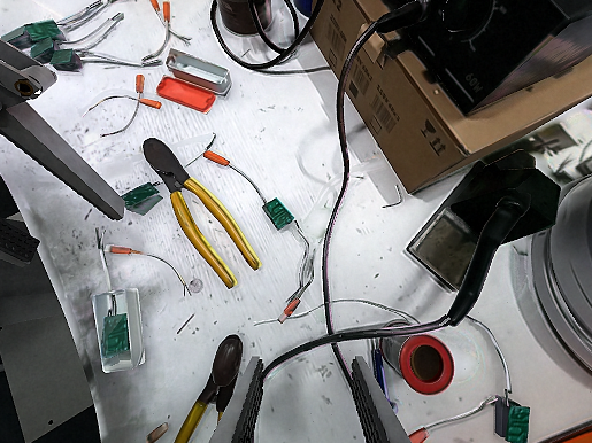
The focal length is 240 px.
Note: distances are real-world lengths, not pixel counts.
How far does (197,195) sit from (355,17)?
241mm

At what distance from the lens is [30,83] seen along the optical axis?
11.1 centimetres

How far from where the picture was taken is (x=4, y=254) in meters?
0.158

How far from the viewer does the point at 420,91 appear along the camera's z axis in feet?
0.632

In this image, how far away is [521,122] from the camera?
184mm

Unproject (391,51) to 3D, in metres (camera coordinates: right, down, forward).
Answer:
(0.083, -0.148, 0.196)

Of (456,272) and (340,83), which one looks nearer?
(340,83)

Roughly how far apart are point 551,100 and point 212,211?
1.056 ft

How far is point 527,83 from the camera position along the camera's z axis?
0.574 feet

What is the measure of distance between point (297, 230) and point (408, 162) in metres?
0.138

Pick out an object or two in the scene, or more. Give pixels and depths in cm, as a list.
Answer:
- green board [515,425]: 22.0 cm
- black soldering iron [490,245]: 19.2 cm
- black cable [406,329]: 16.8 cm

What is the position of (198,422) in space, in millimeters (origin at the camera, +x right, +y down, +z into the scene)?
(-85, 176, 226)

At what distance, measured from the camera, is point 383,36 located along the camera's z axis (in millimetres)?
201

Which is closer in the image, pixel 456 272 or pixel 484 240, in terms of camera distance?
pixel 484 240

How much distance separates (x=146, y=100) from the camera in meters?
0.290

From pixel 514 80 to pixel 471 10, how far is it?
58 millimetres

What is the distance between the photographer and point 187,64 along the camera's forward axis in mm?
301
